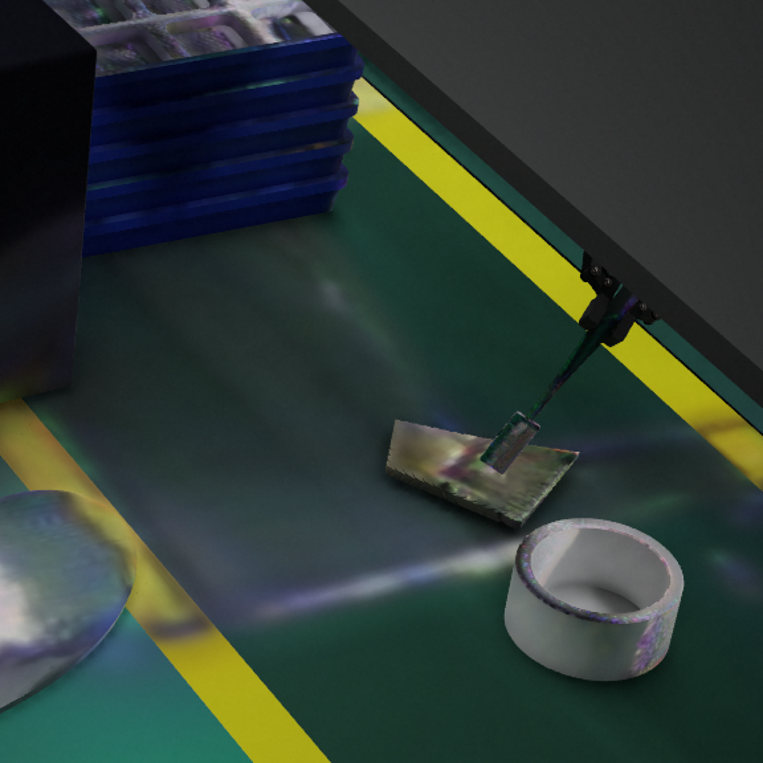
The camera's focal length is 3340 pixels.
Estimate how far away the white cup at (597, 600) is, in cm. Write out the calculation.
True span ≈ 9.7 cm
Edges: (511, 579), (675, 620)
Span in pixels = √((675 − 511)² + (620 − 579)²) = 169 px
Distance from the camera = focal length × true span ÷ span in pixels = 3340 × 9.7 ÷ 169 = 191.7 cm
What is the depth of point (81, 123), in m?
2.013
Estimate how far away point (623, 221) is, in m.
1.465
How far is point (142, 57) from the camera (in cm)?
223.3
